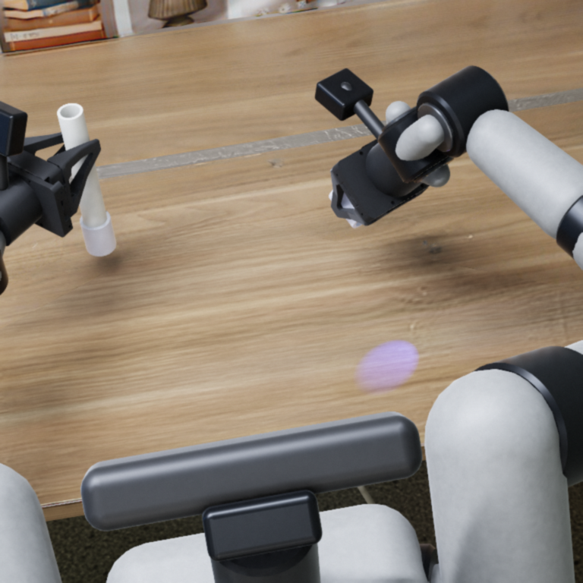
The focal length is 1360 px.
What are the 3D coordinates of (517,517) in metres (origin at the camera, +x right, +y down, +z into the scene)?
(0.131, 0.131, 0.789)

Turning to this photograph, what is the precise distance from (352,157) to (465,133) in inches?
7.22

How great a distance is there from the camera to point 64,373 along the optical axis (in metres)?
1.414

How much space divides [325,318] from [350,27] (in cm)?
51.3

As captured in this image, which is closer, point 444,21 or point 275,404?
point 275,404

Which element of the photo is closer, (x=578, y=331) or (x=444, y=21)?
(x=578, y=331)

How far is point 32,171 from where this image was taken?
1.312 metres

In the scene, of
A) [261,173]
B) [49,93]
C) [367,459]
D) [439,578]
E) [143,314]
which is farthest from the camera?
[49,93]

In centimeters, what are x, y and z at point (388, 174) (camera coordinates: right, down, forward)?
(9.1, -11.0, 128.2)

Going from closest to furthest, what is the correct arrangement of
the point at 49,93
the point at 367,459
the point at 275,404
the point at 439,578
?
the point at 367,459, the point at 439,578, the point at 275,404, the point at 49,93

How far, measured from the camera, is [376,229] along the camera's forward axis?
1532 mm

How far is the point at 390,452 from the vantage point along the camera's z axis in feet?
2.315

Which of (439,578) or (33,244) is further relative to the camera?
(33,244)

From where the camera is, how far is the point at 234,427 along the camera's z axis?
1.353 m

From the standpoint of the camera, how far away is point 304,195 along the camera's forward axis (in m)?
1.577

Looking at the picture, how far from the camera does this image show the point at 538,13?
70.44 inches

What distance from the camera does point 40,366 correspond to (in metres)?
1.422

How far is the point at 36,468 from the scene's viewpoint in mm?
1333

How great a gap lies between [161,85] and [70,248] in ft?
0.984

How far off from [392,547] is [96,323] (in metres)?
0.699

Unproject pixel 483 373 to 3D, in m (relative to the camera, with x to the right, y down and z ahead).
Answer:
(0.115, 0.049, 0.813)

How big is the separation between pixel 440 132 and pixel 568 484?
16.39 inches

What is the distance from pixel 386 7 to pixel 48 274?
2.027 feet
